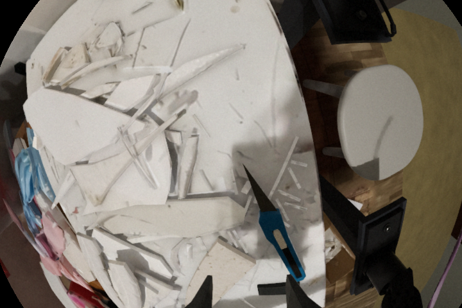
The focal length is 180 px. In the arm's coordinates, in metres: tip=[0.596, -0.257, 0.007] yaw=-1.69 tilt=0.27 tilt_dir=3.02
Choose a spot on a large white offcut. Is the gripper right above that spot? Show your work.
Large white offcut: at (67, 116)
Going straight down, the gripper lands at: (246, 213)
Error right in the image ≈ -0.226 m
Error up in the image ≈ 0.132 m
Image right, in the arm's axes = (cos(yaw), sin(yaw)) = (cos(-1.69), sin(-1.69)) = (-0.119, -0.993)
Image up, in the arm's axes = (-sin(yaw), cos(yaw)) = (0.993, -0.119)
Move = error right × image right + error up × image up = -0.226 × (-0.119, -0.993) + 0.132 × (0.993, -0.119) = (0.158, 0.209) m
Target = tip + move = (0.596, -0.257) + (0.158, 0.209) = (0.754, -0.048) m
Length of the move = √(0.158² + 0.209²) = 0.262 m
Lined up (within 0.02 m)? 0.262 ≥ 0.02, so no
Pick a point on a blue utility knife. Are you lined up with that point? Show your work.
Blue utility knife: at (272, 222)
Going straight down, the gripper lands at: (246, 213)
Error right in the image ≈ 0.028 m
Error up in the image ≈ -0.002 m
Image right, in the arm's axes = (cos(yaw), sin(yaw)) = (cos(-1.69), sin(-1.69)) = (-0.119, -0.993)
Image up, in the arm's axes = (-sin(yaw), cos(yaw)) = (0.993, -0.119)
Move = error right × image right + error up × image up = 0.028 × (-0.119, -0.993) + (-0.002) × (0.993, -0.119) = (-0.005, -0.028) m
Target = tip + move = (0.596, -0.257) + (-0.005, -0.028) = (0.591, -0.285) m
Length of the move = √((-0.005)² + (-0.028)²) = 0.028 m
Lined up (within 0.02 m)? 0.028 ≥ 0.02, so no
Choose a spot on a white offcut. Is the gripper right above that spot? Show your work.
White offcut: at (135, 94)
Going straight down, the gripper lands at: (246, 213)
Error right in the image ≈ -0.113 m
Error up in the image ≈ 0.140 m
Image right, in the arm's axes = (cos(yaw), sin(yaw)) = (cos(-1.69), sin(-1.69)) = (-0.119, -0.993)
Image up, in the arm's axes = (-sin(yaw), cos(yaw)) = (0.993, -0.119)
Move = error right × image right + error up × image up = -0.113 × (-0.119, -0.993) + 0.140 × (0.993, -0.119) = (0.152, 0.096) m
Target = tip + move = (0.596, -0.257) + (0.152, 0.096) = (0.748, -0.161) m
Length of the move = √(0.152² + 0.096²) = 0.180 m
Lined up (within 0.02 m)? 0.180 ≥ 0.02, so no
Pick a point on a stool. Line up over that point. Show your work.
Stool: at (373, 115)
Going straight down, the gripper lands at: (246, 213)
Error right in the image ≈ 0.277 m
Error up in the image ≈ 0.127 m
Image right, in the arm's axes = (cos(yaw), sin(yaw)) = (cos(-1.69), sin(-1.69)) = (-0.119, -0.993)
Image up, in the arm's axes = (-sin(yaw), cos(yaw)) = (0.993, -0.119)
Move = error right × image right + error up × image up = 0.277 × (-0.119, -0.993) + 0.127 × (0.993, -0.119) = (0.093, -0.290) m
Target = tip + move = (0.596, -0.257) + (0.093, -0.290) = (0.689, -0.547) m
Length of the move = √(0.093² + (-0.290)²) = 0.305 m
Already lined up (within 0.02 m)? 0.305 ≥ 0.02, so no
